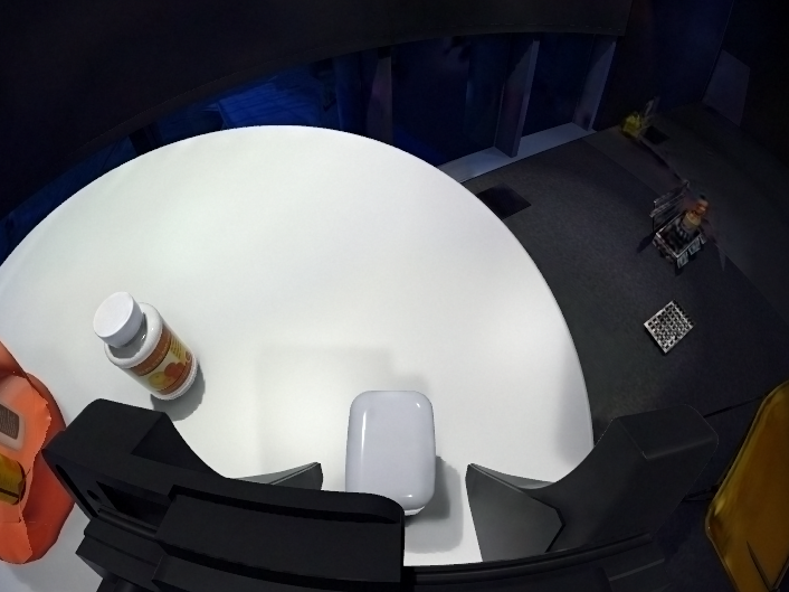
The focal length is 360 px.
[INFO] point [374, 409] relative offset (hand frame): left 0.9 centimetres, then up 1.7 centimetres, then forward 2.5 centimetres
[INFO] point [474, 432] left or right of hand: right
[INFO] gripper approach offset of point [258, 301]: 18.6 centimetres
[INFO] lens-to-point [474, 432] distance: 24.5 centimetres
[INFO] side offset from the jaws to point [258, 301]: left 13.0 centimetres
